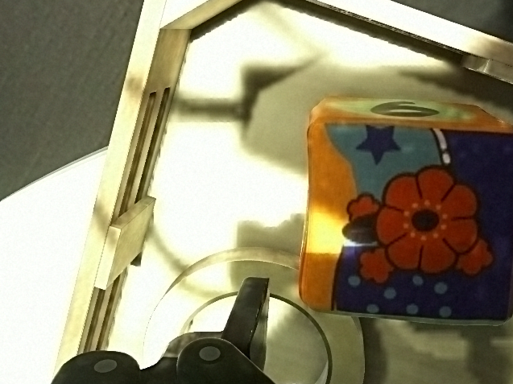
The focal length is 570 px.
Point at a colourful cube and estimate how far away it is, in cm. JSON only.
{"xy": [426, 192], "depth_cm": 20.3}
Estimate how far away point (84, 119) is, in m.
1.04
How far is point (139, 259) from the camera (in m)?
0.30
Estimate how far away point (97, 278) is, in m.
0.25
